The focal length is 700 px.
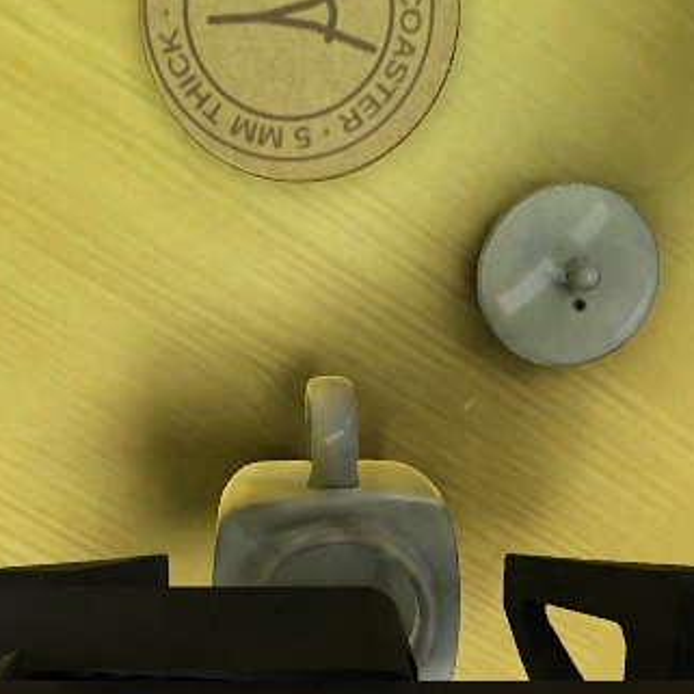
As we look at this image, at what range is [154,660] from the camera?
3.43 inches

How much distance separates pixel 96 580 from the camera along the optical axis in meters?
0.12

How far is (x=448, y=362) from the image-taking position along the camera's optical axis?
0.23m

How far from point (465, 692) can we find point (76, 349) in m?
0.17

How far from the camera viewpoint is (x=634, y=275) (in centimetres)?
21.7

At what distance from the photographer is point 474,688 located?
0.08 metres

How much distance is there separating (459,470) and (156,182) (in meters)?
0.14

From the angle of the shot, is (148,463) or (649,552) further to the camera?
(649,552)

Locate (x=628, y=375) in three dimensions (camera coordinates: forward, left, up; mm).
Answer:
(237, -91, -10)

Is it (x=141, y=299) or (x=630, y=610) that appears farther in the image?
(x=141, y=299)

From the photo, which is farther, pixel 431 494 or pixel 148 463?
pixel 148 463

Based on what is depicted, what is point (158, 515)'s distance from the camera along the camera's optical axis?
0.23 meters

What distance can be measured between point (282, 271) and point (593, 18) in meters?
0.12

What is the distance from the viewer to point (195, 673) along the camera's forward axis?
8.0 centimetres

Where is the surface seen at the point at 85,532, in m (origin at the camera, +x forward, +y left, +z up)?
(0.226, 0.088, -0.063)

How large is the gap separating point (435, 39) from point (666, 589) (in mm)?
165

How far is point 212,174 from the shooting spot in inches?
8.53
